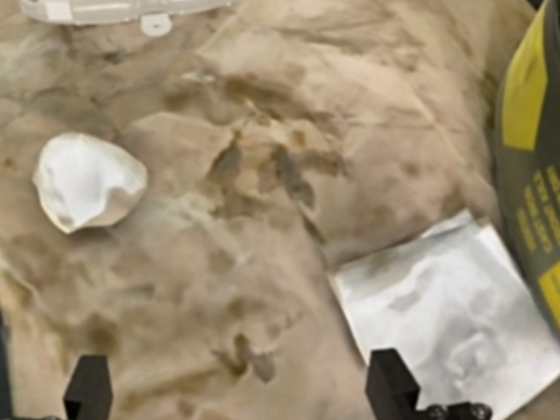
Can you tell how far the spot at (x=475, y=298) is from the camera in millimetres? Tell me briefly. Close to 251 mm.
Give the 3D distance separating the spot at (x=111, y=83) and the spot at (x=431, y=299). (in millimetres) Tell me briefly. About 226 mm.
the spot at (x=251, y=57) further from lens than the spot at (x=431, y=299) Yes
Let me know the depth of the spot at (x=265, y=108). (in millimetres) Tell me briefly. Estimated at 307 mm.
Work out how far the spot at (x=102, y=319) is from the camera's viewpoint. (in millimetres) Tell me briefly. Approximately 228 mm.
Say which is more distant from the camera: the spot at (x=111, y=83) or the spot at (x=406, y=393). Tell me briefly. That would be the spot at (x=111, y=83).
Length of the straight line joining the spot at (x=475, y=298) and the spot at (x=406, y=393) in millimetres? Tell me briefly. About 146 mm, straight-line.
